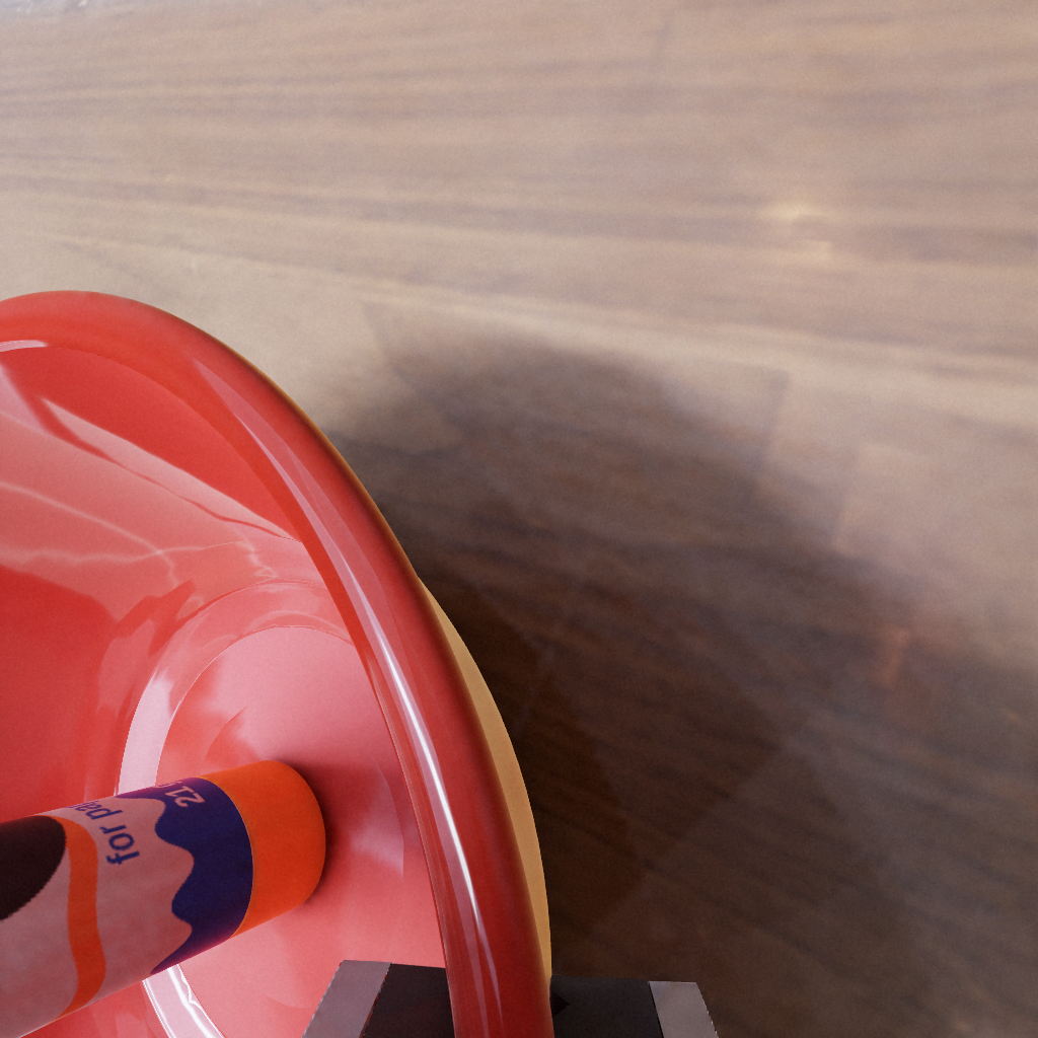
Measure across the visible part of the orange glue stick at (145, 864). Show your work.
Real span ≈ 2.5 cm
Endpoints: (128, 791), (170, 966)
Span in pixels = sqrt((170 - 128)^2 + (966 - 791)^2) = 180 px
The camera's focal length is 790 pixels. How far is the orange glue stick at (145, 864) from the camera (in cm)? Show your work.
Depth = focal length * real span / span in pixels = 790 * 2.5 / 180 = 11.0 cm
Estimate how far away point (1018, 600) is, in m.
0.10
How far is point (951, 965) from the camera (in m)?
0.10
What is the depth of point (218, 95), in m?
0.20
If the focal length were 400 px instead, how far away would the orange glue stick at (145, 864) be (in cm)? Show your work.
Depth = focal length * real span / span in pixels = 400 * 2.5 / 180 = 5.6 cm
